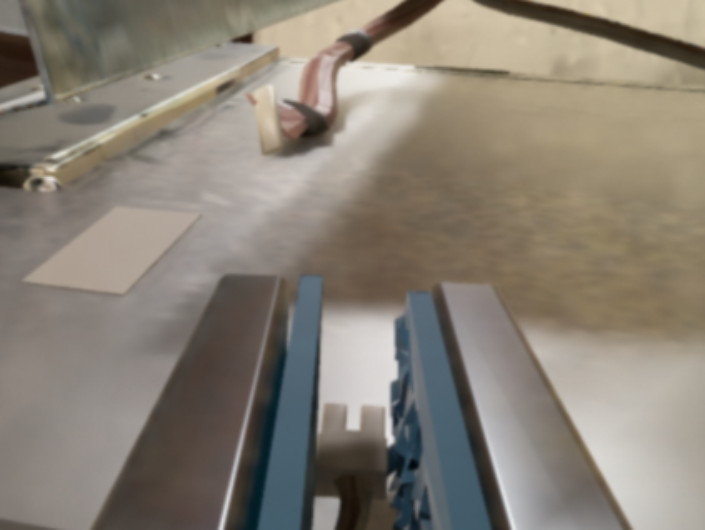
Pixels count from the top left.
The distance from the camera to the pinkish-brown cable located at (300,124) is 257 millimetres.
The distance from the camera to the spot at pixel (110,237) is 186 millimetres.
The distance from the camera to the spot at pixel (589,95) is 354 millimetres.
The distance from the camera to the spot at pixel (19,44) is 998 millimetres.
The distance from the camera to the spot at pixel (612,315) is 163 millimetres.
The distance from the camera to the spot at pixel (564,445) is 61 millimetres.
